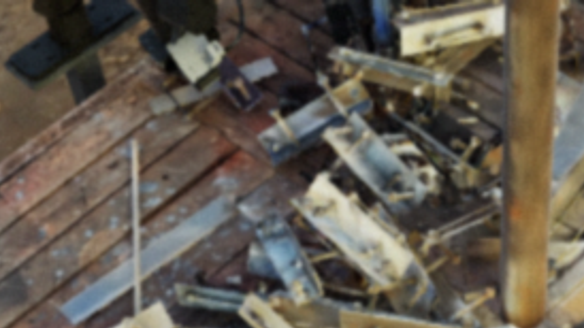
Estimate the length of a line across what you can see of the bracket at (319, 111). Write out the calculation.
True size: about 15.7 cm
Opposite edges: (266, 147), (361, 84)
Apparent size = sqrt((361 - 266)^2 + (147 - 84)^2) = 114 px
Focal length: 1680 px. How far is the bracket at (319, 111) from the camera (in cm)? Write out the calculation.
Depth = focal length * true size / apparent size = 1680 * 15.7 / 114 = 231.4 cm
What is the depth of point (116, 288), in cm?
223.4
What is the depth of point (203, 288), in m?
2.155
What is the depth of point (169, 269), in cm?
224.5
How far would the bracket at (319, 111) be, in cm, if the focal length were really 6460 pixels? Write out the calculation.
Depth = focal length * true size / apparent size = 6460 * 15.7 / 114 = 889.7 cm
